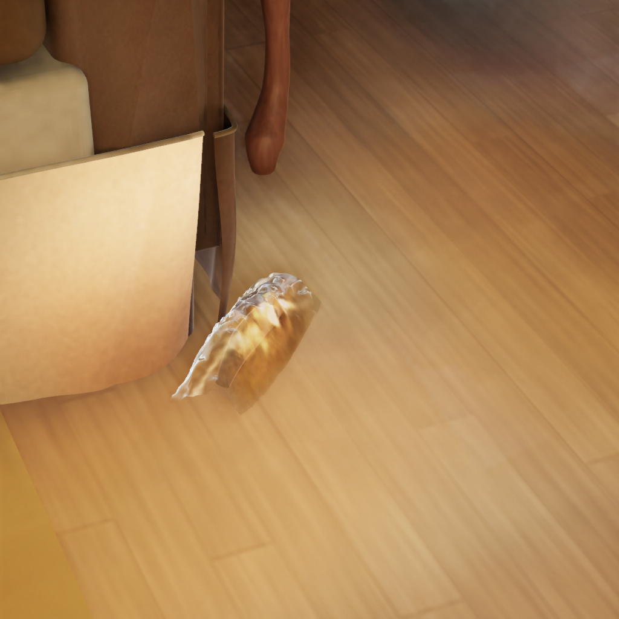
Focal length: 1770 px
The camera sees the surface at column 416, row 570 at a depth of 5 feet.
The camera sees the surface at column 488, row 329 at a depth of 6 feet.
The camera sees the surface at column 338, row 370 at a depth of 5 feet.
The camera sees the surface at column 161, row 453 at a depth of 5 feet.
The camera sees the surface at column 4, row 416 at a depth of 5 feet.
